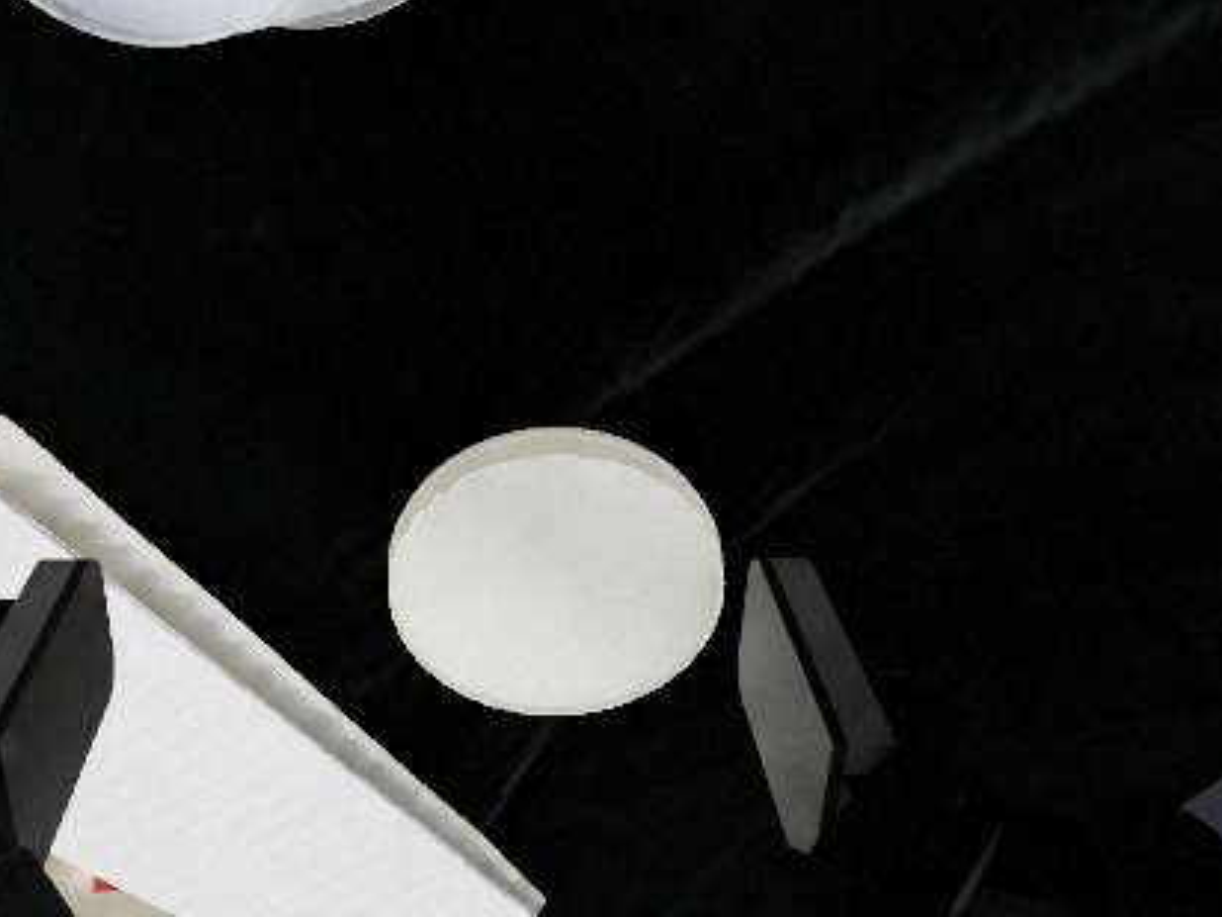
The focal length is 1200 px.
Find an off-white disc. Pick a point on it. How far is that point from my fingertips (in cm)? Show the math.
Where the fingertips would meet: pixel (427, 590), depth ≈ 16.6 cm
Off-white disc: pixel (603, 535), depth ≈ 27.1 cm
Ahead = object depth - fingertip depth = 27.1 - 16.6 = 10.5 cm
Right of the fingertips ≈ 3.7 cm
Down from the fingertips ≈ 0.6 cm
Total distance = √(ahead² + right² + down²) = √(10.5² + 3.7² + 0.6²) = 11.1 cm
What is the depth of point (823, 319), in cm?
25.5
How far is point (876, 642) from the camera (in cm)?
14.4
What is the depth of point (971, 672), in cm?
30.3
